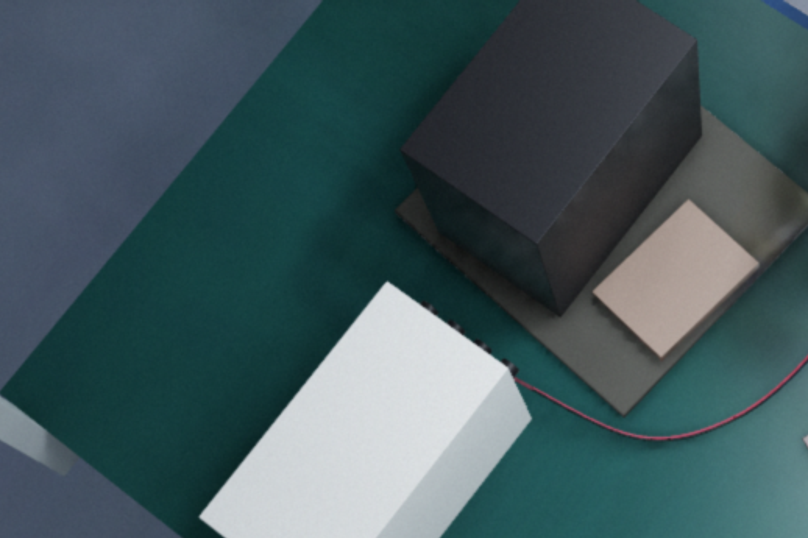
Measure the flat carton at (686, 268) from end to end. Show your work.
Actual size: about 12.6 cm
Edges: (626, 327), (724, 232)
Apparent size = sqrt((724 - 626)^2 + (327 - 232)^2) = 136 px
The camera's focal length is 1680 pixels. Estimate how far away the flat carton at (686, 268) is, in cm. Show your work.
Depth = focal length * actual size / apparent size = 1680 * 12.6 / 136 = 155.6 cm
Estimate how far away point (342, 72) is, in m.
1.638
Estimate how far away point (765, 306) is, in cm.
153.6
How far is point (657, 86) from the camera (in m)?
1.381
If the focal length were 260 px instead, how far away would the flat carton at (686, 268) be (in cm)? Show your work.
Depth = focal length * actual size / apparent size = 260 * 12.6 / 136 = 24.1 cm
